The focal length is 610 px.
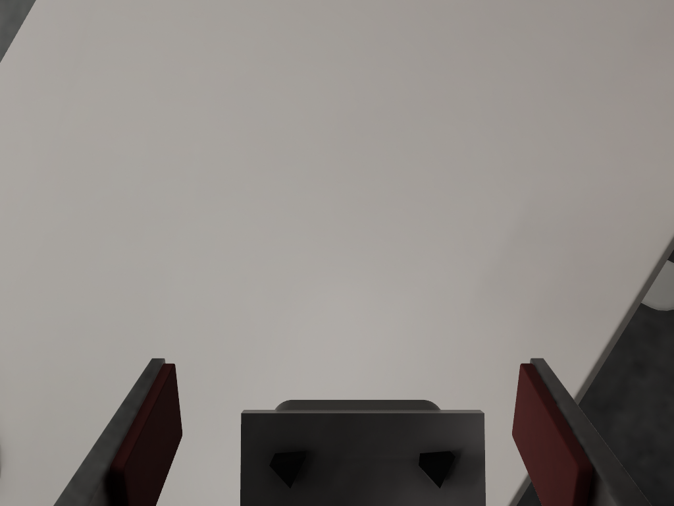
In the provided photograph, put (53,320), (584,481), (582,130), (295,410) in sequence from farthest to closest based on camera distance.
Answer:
1. (53,320)
2. (582,130)
3. (584,481)
4. (295,410)

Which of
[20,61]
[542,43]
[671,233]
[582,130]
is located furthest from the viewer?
[20,61]

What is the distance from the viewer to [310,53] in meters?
0.480

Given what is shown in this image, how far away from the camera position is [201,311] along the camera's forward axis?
466mm

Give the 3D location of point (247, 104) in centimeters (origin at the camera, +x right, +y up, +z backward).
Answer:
(-7.3, 12.2, -49.8)

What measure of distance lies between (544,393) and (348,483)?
0.094 meters

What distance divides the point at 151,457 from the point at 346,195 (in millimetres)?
307

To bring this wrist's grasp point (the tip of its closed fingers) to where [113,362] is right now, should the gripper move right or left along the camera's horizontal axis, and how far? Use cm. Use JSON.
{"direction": "left", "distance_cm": 18.6}

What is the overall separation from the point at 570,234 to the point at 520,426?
0.707 feet

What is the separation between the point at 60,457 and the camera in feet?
1.634

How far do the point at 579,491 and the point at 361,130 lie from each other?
0.344 metres

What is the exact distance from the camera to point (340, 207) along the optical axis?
0.429m

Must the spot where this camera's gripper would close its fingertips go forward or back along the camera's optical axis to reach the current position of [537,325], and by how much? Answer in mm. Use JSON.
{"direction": "forward", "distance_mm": 180}

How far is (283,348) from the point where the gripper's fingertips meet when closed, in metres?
0.262

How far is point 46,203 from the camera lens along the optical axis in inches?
23.38

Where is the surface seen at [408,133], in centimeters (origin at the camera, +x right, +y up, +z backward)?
(4.9, 8.3, -41.8)

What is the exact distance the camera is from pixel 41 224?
589 millimetres

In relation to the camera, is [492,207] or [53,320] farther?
[53,320]

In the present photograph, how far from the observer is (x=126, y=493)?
4.89 inches

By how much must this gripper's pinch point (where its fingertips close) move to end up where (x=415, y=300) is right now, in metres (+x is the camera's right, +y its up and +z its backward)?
(0.047, 0.009, -0.220)

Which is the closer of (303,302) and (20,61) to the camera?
(303,302)

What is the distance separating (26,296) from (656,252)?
1.732 ft

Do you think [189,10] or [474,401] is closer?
[474,401]

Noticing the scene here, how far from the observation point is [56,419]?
51.1 centimetres

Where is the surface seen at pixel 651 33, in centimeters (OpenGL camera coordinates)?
(18.5, 12.9, -35.7)

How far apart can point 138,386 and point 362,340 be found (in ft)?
0.841

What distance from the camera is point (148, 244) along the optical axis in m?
0.512
